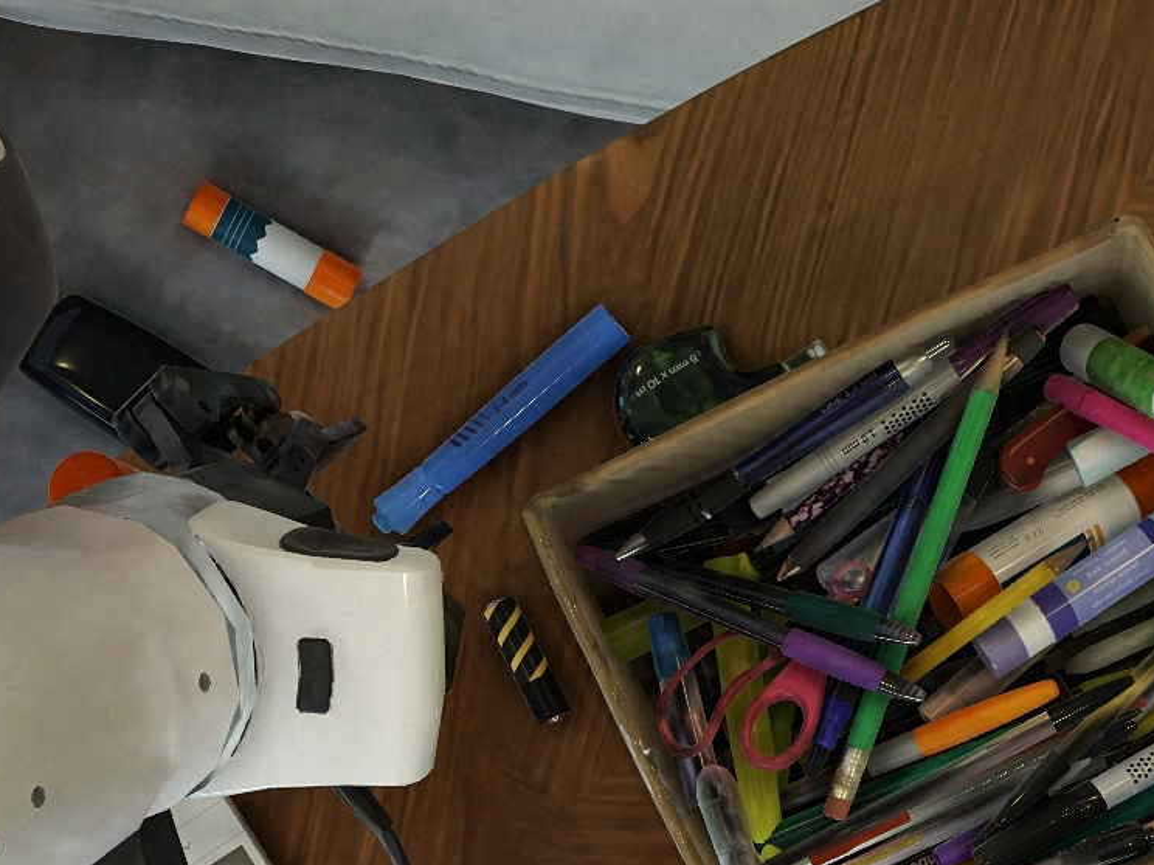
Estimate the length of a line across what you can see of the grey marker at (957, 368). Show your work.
True span ≈ 13.6 cm
Opposite edges: (752, 509), (1073, 290)
Span in the image = √((1073 - 752)² + (509 - 290)²) = 389 px
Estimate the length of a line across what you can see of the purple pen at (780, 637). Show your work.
True span ≈ 13.9 cm
Opposite edges: (574, 551), (924, 697)
Span in the image = √((924 - 574)² + (697 - 551)²) = 379 px
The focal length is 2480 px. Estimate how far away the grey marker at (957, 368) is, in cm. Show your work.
Depth = focal length · true span / span in the image = 2480 · 13.6 / 389 = 86.7 cm
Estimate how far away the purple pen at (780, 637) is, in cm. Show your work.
Depth = focal length · true span / span in the image = 2480 · 13.9 / 379 = 91.0 cm
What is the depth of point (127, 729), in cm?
60.1
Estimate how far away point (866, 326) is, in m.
0.947
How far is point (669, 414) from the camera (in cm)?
92.5
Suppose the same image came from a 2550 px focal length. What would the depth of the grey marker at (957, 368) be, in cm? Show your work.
Depth = focal length · true span / span in the image = 2550 · 13.6 / 389 = 89.2 cm
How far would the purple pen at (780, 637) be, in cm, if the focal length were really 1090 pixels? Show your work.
Depth = focal length · true span / span in the image = 1090 · 13.9 / 379 = 40.0 cm
